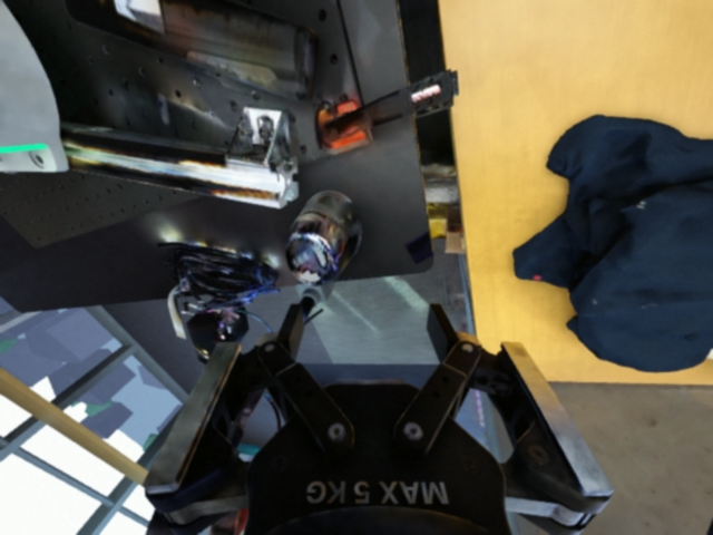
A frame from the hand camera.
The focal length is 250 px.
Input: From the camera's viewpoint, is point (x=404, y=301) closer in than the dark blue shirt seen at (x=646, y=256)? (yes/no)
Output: No
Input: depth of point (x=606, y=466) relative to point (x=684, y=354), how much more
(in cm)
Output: 6.7 centimeters
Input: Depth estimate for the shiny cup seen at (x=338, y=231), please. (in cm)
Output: 22.8 centimeters
